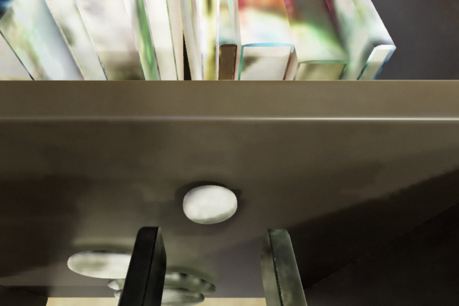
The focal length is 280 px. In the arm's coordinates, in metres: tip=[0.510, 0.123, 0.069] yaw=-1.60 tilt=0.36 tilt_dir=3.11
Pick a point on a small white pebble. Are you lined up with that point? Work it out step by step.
Small white pebble: pixel (218, 201)
Going straight down, the gripper lands at: (212, 215)
Gap right in the image ≈ 0.002 m
Gap up in the image ≈ 0.005 m
Image right, in the arm's axes = (cos(yaw), sin(yaw)) = (cos(-1.60), sin(-1.60)) = (-0.029, -1.000)
Image up, in the arm's axes = (-sin(yaw), cos(yaw)) = (1.000, -0.029)
Move = gap right · image right + gap up · image up = 0.002 · (-0.029, -1.000) + 0.005 · (1.000, -0.029) = (0.005, -0.002) m
Target = tip + move = (0.510, 0.123) + (0.005, -0.002) = (0.515, 0.121) m
Distance to move = √(0.005² + (-0.002)²) = 0.005 m
Lined up (within 0.02 m)? 0.005 < 0.02, so yes
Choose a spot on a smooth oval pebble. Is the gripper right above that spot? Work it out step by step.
Smooth oval pebble: pixel (119, 259)
Going straight down, the gripper lands at: (212, 215)
Gap right in the image ≈ -0.057 m
Gap up in the image ≈ -0.087 m
Image right, in the arm's axes = (cos(yaw), sin(yaw)) = (cos(-1.60), sin(-1.60)) = (-0.029, -1.000)
Image up, in the arm's axes = (-sin(yaw), cos(yaw)) = (1.000, -0.029)
Move = gap right · image right + gap up · image up = -0.057 · (-0.029, -1.000) + (-0.087) · (1.000, -0.029) = (-0.085, 0.060) m
Target = tip + move = (0.510, 0.123) + (-0.085, 0.060) = (0.425, 0.183) m
Distance to move = √((-0.085)² + 0.060²) = 0.104 m
Lined up (within 0.02 m)? 0.104 ≥ 0.02, so no
